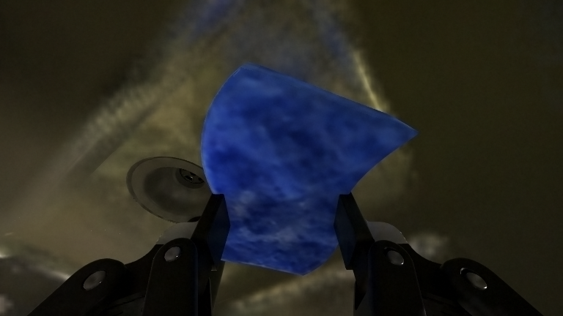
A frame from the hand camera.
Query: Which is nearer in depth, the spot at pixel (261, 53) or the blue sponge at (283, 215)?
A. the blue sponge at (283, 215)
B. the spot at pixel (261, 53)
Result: A
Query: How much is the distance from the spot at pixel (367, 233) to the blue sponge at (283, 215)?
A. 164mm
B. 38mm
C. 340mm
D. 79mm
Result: B
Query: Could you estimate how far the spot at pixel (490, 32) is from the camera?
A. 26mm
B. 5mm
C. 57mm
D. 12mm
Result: C
